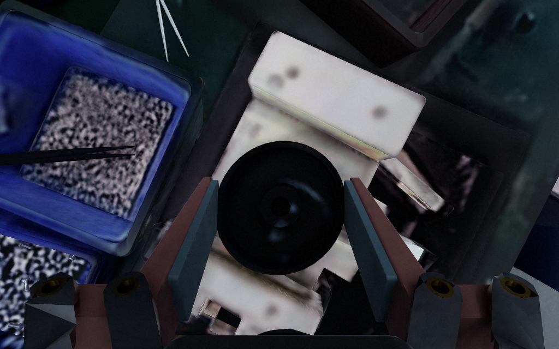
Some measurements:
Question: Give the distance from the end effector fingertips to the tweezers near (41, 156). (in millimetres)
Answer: 189 mm.

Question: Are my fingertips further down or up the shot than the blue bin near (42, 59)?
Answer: Down.

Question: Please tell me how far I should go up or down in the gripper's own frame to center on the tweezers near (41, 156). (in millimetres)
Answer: 11 mm down.

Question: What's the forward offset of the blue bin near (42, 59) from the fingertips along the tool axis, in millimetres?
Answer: 116 mm.

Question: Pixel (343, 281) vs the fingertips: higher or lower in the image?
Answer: Lower.

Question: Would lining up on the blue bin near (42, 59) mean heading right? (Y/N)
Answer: N.

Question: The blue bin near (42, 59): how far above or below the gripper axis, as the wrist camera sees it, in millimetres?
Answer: 52 mm up.

